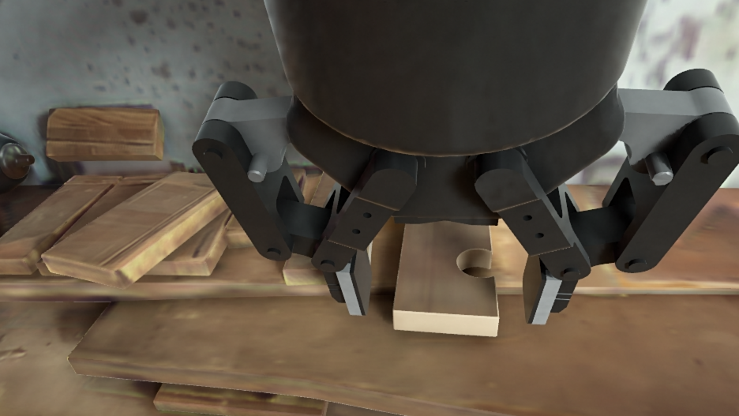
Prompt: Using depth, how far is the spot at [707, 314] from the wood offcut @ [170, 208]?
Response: 26.0 cm

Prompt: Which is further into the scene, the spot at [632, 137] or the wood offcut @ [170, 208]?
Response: the wood offcut @ [170, 208]

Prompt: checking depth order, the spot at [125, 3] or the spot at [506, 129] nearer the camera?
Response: the spot at [506, 129]

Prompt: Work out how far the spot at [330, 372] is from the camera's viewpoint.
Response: 20.4 cm

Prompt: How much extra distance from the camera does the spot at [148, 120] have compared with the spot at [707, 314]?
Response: 8.7 cm

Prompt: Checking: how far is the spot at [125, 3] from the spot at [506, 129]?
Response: 26.5 cm

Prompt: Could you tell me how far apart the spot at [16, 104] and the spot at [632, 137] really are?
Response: 34.7 cm

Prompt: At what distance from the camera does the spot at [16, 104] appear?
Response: 31.2 cm

